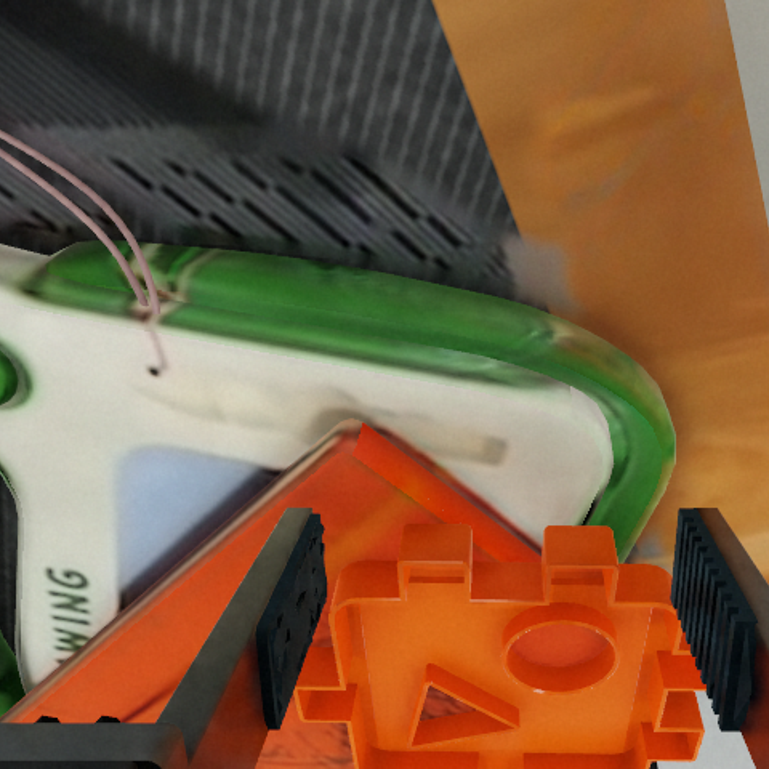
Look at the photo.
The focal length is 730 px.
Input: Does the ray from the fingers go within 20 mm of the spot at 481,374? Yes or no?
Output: No.
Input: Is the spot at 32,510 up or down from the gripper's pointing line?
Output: down
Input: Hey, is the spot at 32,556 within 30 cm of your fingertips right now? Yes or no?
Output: Yes.
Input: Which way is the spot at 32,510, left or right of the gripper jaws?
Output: left
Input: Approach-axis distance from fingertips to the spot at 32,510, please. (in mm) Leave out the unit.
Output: 41
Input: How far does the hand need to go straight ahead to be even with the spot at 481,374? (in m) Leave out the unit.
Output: 0.028
